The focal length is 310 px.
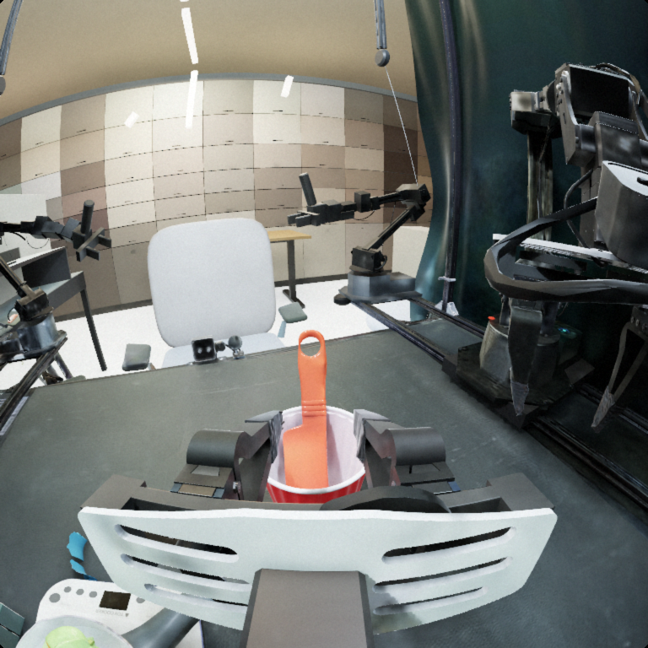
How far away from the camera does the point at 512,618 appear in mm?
146

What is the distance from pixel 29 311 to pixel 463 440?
929 mm

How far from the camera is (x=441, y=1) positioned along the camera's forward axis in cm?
45.9

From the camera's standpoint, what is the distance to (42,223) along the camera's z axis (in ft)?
1.63

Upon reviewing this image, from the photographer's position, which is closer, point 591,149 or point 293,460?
point 591,149

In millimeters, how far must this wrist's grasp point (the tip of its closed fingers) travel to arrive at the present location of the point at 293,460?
111

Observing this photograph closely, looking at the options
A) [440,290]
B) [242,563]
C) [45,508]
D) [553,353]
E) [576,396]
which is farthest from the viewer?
[440,290]

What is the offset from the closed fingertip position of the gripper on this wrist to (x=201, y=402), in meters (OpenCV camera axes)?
(-0.190, 0.068, 0.277)

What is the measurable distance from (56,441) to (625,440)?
0.88 m

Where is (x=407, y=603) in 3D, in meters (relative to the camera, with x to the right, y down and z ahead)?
(0.070, 0.234, 0.183)

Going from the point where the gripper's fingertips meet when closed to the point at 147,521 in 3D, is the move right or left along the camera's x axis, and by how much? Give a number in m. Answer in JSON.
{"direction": "left", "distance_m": 0.044}

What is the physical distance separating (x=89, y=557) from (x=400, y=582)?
30.4 cm

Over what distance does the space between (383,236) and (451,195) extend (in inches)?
9.69

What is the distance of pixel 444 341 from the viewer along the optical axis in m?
0.66

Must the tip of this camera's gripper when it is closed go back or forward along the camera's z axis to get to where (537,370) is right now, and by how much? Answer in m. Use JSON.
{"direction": "forward", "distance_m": 0.199}

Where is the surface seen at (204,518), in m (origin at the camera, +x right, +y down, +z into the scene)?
(-0.029, 0.047, 0.062)

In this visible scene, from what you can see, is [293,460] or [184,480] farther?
[293,460]

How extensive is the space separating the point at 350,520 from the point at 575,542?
0.34m

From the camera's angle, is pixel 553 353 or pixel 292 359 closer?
pixel 553 353

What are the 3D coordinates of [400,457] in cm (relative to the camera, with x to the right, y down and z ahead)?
(2.7, 4.7, 10.2)

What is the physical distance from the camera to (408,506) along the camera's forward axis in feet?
0.23

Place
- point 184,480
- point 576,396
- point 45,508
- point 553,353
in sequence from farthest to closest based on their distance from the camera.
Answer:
point 576,396
point 553,353
point 45,508
point 184,480

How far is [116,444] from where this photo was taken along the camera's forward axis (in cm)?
35.3

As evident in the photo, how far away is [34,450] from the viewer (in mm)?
304

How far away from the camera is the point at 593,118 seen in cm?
10.2

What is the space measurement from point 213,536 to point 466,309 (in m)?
0.77

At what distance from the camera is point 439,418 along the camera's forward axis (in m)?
0.42
